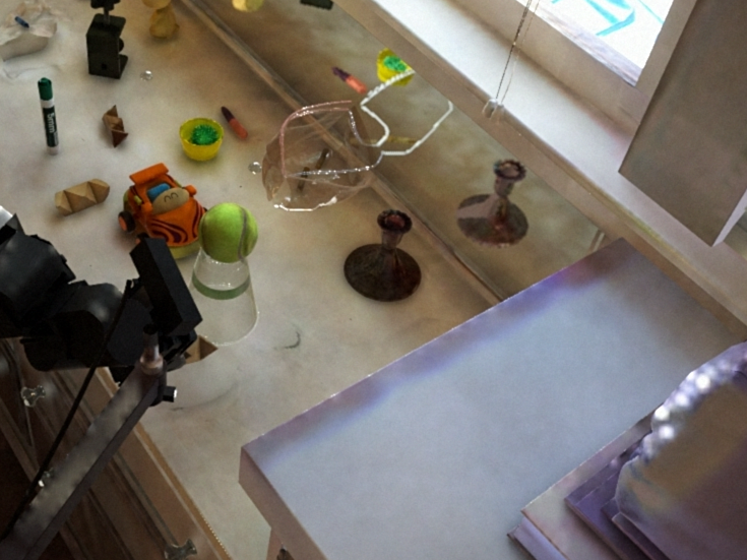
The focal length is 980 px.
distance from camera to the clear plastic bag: 1.29 metres
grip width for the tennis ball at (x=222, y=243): 0.06 metres
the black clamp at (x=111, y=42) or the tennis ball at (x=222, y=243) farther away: the black clamp
